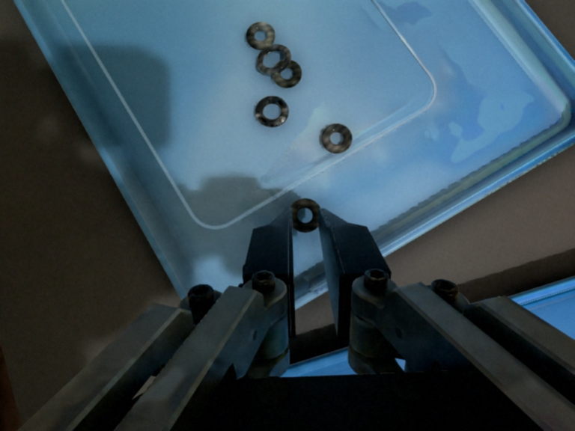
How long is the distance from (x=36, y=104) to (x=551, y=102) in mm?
255

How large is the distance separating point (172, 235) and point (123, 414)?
0.360 ft

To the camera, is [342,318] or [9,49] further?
[9,49]

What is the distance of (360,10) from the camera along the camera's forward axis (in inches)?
6.33

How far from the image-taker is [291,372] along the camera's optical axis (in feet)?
0.420

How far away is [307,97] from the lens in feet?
0.510

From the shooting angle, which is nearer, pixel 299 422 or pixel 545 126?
pixel 299 422

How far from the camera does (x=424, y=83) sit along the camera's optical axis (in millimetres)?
155

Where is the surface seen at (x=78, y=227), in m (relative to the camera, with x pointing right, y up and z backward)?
(-0.101, -0.006, -0.153)

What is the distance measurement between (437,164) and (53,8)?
0.211 m

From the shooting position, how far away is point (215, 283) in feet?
0.476

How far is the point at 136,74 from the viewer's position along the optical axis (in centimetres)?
16.0

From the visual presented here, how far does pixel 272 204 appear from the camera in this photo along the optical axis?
149 mm

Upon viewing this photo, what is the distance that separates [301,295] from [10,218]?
5.76 inches

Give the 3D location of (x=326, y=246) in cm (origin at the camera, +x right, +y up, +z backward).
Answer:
(1.3, -1.0, -10.6)

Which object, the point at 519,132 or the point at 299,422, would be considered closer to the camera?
the point at 299,422

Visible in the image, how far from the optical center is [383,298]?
0.065 metres

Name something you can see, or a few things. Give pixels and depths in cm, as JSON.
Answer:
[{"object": "metal ring", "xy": [309, 203], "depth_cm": 13.4}]
